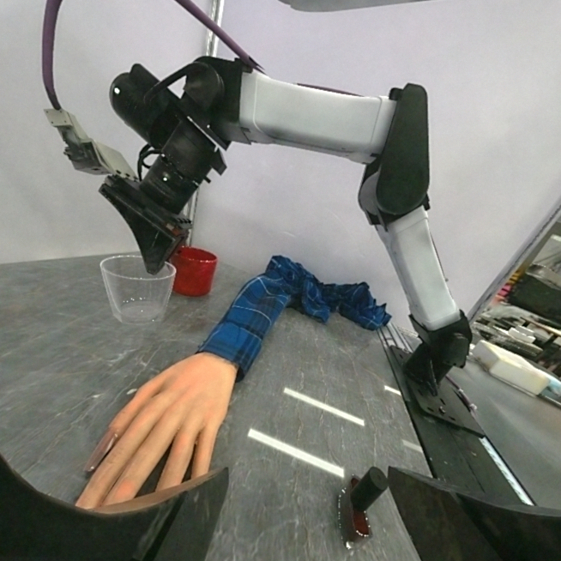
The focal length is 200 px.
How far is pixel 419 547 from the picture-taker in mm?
63

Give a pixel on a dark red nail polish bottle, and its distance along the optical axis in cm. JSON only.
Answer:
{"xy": [348, 522], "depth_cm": 13.2}

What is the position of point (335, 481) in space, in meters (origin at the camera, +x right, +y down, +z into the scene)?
(0.057, 0.204, 0.170)

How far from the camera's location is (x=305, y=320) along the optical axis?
0.480 metres

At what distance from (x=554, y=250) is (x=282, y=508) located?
1.025 metres

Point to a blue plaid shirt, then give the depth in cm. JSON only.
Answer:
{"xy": [359, 303], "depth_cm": 56.0}

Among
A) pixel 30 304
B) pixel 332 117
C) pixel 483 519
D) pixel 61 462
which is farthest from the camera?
pixel 30 304

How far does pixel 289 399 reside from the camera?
0.248 metres

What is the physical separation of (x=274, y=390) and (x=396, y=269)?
270mm

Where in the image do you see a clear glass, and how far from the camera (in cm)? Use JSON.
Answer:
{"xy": [142, 307], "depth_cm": 28.9}

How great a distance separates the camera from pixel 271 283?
1.468 feet

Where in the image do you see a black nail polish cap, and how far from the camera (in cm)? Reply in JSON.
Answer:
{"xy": [376, 487], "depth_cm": 12.4}

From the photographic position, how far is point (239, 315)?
0.970 feet

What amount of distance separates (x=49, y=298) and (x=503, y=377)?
994mm

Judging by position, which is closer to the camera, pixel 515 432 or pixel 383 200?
pixel 383 200

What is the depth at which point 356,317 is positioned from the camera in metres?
0.550

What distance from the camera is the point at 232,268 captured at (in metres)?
0.675

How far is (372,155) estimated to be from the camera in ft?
0.869

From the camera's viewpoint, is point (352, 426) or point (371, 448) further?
point (352, 426)

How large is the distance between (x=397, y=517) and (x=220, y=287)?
0.485m

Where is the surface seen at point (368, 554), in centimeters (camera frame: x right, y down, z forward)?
(7.2, 22.2, 12.8)
